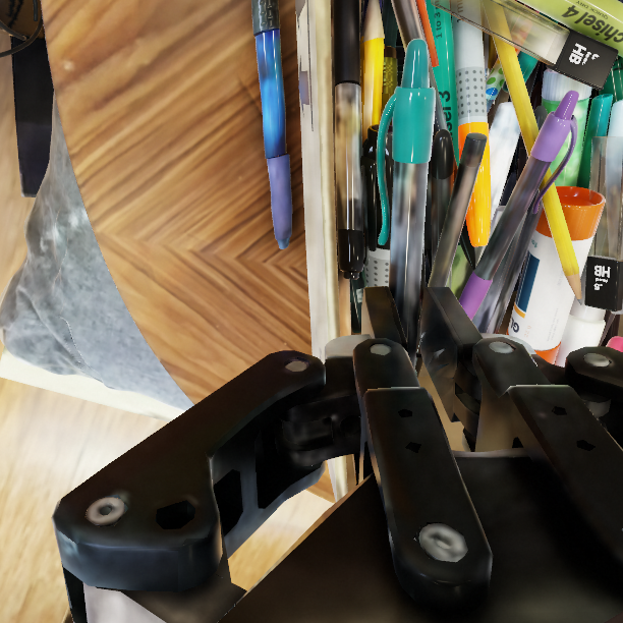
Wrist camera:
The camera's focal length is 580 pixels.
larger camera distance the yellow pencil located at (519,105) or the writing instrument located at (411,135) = the yellow pencil
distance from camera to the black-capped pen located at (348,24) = 22 centimetres
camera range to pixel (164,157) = 28 centimetres
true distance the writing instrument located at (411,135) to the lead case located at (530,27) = 12 centimetres
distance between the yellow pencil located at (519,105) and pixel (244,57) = 12 centimetres
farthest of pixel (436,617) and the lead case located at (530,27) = the lead case located at (530,27)
